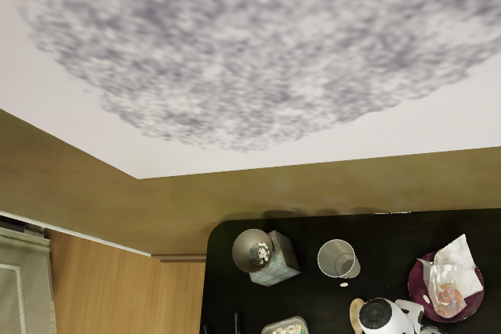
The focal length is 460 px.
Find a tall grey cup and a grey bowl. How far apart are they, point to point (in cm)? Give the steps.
Tall grey cup: pixel (344, 260), depth ≈ 134.0 cm
Grey bowl: pixel (240, 247), depth ≈ 131.3 cm
Difference in the image plane ≈ 30.3 cm
Depth difference = 134.0 - 131.3 = 2.7 cm
Total distance = sqrt(difference in the image plane^2 + depth difference^2) = sqrt(30.3^2 + 2.7^2) = 30.4 cm
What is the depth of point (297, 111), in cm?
68.6
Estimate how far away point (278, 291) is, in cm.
139.8
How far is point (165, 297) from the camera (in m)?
2.359
